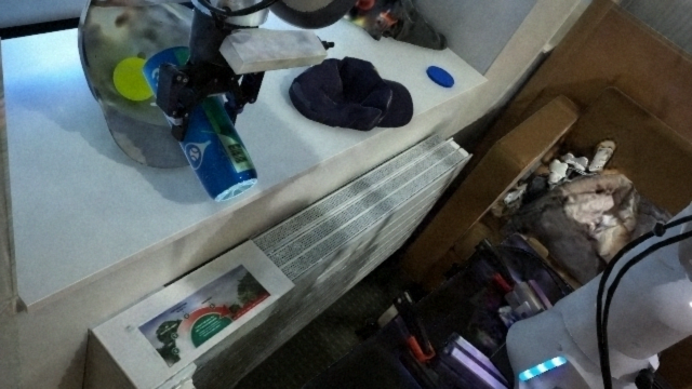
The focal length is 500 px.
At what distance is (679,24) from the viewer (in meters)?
1.64

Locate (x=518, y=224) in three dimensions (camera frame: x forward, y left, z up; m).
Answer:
(1.433, -0.499, -0.086)

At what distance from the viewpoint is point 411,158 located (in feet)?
4.27

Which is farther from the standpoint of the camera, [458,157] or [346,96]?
[458,157]

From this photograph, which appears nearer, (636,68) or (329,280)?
(329,280)

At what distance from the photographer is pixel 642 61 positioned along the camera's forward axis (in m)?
1.68

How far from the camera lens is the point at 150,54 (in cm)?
80.3

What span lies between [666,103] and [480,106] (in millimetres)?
630

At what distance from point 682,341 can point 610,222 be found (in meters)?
0.42

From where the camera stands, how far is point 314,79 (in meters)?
0.96

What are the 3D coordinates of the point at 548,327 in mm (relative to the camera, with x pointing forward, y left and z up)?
(667, -273, -180)

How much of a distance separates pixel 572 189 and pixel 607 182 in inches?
4.68

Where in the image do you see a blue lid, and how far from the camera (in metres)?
[433,70], 1.278 metres

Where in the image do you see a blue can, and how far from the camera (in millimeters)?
[209, 161], 626 millimeters

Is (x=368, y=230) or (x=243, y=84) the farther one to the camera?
(x=368, y=230)

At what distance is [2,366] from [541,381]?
680 millimetres

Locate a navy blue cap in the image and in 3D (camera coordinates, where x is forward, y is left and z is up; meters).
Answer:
(368,106), at (0.975, -0.044, 0.173)

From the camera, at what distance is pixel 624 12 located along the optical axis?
1664 millimetres

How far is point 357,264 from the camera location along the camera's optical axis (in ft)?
4.10

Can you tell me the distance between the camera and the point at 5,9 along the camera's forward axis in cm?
69.1
